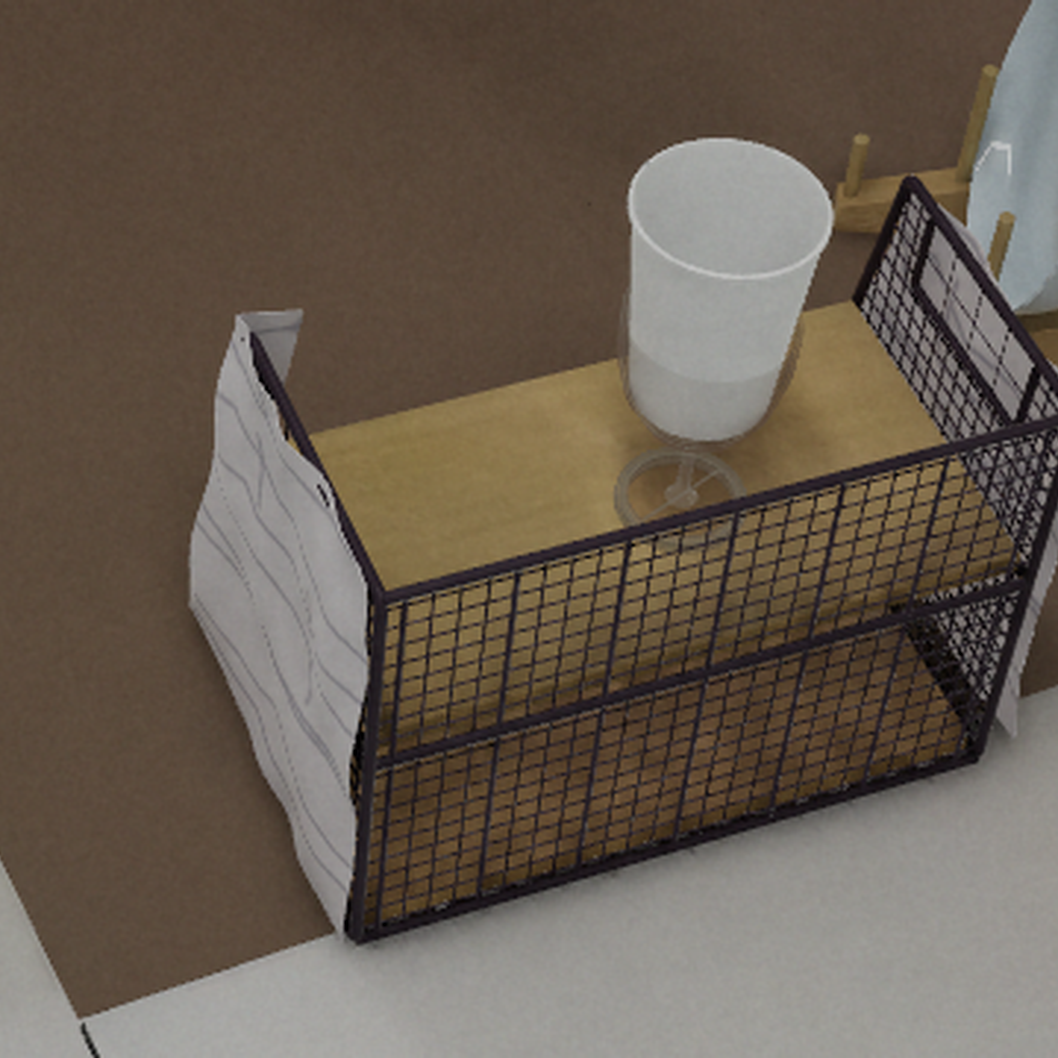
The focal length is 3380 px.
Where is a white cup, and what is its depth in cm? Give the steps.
Position in the image: (742, 221)
Opposite edges: (730, 138), (730, 381)
Apparent span = 381 - 138 = 243 px
Actual span ~ 9.5 cm
Depth = focal length * actual span / apparent span = 3380 * 9.5 / 243 = 132.1 cm
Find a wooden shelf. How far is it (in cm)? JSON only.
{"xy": [580, 659], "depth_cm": 135.6}
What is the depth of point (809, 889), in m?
1.461
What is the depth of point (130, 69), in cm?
178.9
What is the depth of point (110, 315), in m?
1.666
